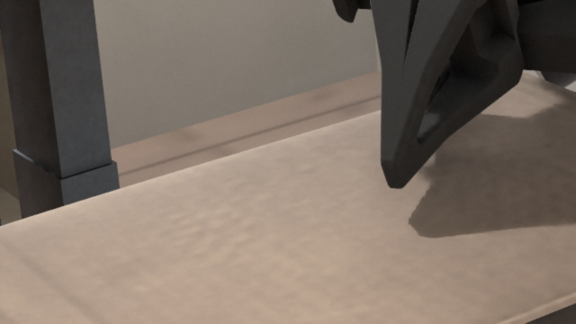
Operator: Estimate how far from the lens the spot at (105, 209) is.
Robot: Its depth is about 24.5in.
Operator: What's the camera's distance to the spot at (523, 12)?
Robot: Its depth is about 25.3in.
Operator: For this image, determine the depth of the spot at (24, 96).
Robot: 52.4in from the camera.
Operator: depth of the spot at (161, 230)
Robot: It's 23.8in away.
